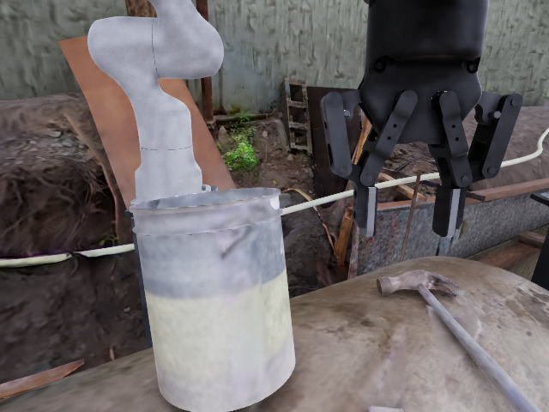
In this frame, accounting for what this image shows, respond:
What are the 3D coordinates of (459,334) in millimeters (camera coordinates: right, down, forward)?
(259, 180, 474)

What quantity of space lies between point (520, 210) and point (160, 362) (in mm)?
1862

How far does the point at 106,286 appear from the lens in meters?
1.032

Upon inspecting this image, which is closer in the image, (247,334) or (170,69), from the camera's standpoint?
(247,334)

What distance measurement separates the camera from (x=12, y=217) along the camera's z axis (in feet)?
2.875

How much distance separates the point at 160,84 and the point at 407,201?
95.1 centimetres

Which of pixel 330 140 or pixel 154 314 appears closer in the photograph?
pixel 330 140

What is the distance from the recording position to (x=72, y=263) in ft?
3.119

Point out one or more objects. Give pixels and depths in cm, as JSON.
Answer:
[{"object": "white hose", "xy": [16, 263], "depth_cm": 91.1}, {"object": "concrete hollow block", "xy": [286, 108], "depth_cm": 166.2}, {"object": "bucket", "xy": [234, 313], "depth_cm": 33.4}]

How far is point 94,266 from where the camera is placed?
993 millimetres

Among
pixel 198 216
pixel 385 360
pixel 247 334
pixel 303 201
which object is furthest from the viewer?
pixel 303 201

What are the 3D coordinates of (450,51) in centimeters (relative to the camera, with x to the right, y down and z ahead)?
(10.6, -9.3, 20.3)

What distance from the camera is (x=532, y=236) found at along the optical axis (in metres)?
1.313

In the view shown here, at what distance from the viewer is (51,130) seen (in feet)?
3.493

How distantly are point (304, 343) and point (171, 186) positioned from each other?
43.1 centimetres

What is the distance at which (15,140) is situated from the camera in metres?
0.996

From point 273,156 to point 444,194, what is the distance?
4.725ft

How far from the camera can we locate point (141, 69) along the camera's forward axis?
64.2 centimetres
